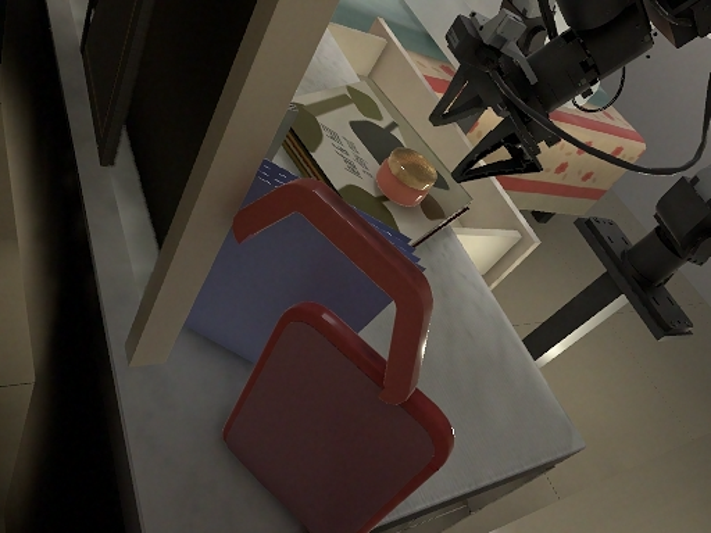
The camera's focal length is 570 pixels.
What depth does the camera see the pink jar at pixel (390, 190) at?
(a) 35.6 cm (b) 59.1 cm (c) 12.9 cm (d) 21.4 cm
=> b
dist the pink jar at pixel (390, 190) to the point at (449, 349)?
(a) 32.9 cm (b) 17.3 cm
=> b
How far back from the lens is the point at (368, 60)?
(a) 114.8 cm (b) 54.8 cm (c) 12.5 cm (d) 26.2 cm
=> a
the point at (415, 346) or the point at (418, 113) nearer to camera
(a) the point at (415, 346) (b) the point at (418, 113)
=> a
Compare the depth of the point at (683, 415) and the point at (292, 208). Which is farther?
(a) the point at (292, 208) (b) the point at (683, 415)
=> b
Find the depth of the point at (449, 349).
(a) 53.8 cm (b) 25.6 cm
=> a
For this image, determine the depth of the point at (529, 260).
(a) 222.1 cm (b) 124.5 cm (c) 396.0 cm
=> a
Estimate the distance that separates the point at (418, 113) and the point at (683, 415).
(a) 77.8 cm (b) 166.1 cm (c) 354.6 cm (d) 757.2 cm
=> b
